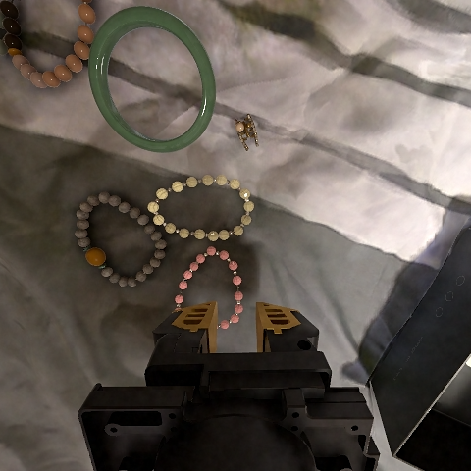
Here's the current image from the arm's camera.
**Question:** left or right of the jaws: the yellow bead bracelet located at (157, 221)
**Answer:** left

**Question:** Figure out the distance from the fingertips to the pink bead bracelet located at (226, 324). Answer in inches. Digits only.
**Answer:** 0.8

**Question:** State the lateral offset of the small hair clip with respect to the gripper tips. Answer in inches.
**Answer:** 0.1 to the right

**Question:** Distance-wise, which is closer to the fingertips: the surface at (406, 365) or the grey bead bracelet located at (97, 254)?
**Answer:** grey bead bracelet located at (97, 254)

